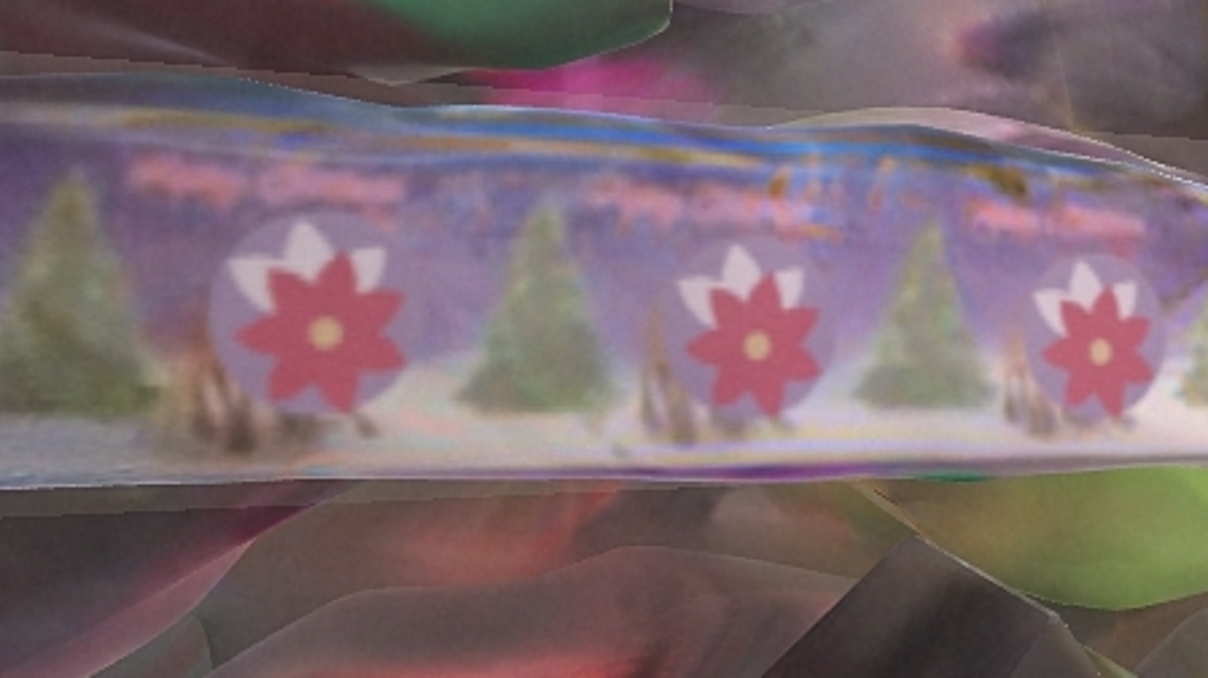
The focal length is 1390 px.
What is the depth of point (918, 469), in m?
0.21
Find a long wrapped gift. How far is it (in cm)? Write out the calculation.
Location: (991, 326)
Edge pixels: (569, 94), (569, 492)
Apparent span = 492 − 94 = 398 px
Real span ≈ 5.6 cm
Depth = focal length × real span / apparent span = 1390 × 5.6 / 398 = 19.6 cm
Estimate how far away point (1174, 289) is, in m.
0.23
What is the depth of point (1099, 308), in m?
0.22
